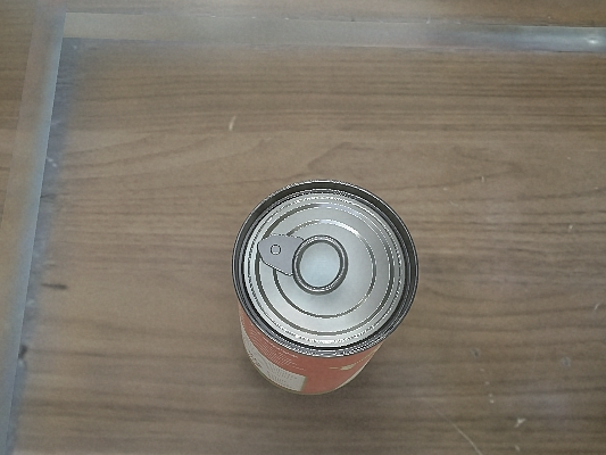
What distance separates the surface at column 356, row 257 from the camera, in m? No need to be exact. approximately 0.25 m
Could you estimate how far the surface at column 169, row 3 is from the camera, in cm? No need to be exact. approximately 41 cm
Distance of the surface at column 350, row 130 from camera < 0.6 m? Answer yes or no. yes
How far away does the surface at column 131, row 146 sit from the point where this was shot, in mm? approximately 372 mm
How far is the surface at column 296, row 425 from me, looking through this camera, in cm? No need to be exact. approximately 32 cm
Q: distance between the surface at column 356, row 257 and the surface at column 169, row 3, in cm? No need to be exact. approximately 24 cm
